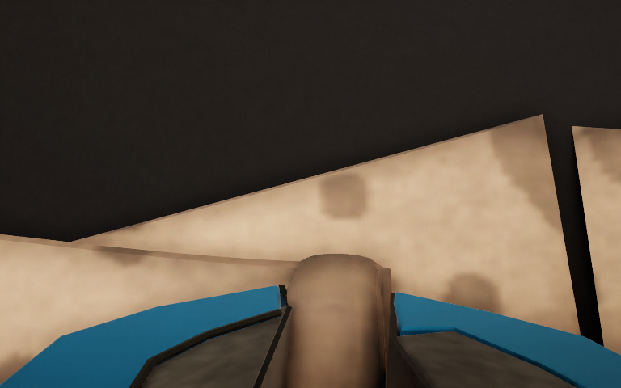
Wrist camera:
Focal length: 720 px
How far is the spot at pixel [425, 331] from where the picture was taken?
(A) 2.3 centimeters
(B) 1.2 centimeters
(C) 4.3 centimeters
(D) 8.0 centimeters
(D) 8.0 centimeters

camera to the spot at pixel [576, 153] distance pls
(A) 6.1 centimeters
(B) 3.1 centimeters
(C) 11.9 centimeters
(C) 11.9 centimeters

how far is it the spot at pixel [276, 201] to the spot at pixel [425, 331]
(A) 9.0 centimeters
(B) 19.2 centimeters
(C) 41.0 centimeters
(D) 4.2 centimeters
(D) 4.2 centimeters

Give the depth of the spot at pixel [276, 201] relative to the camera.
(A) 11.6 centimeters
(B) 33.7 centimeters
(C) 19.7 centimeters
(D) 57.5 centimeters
(A) 11.6 centimeters

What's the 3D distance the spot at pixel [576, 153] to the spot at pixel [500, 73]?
2.0 centimeters

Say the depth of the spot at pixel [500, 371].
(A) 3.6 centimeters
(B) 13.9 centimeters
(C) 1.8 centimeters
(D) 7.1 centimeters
(D) 7.1 centimeters

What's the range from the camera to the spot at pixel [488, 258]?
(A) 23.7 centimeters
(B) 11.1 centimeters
(B) 11.1 centimeters

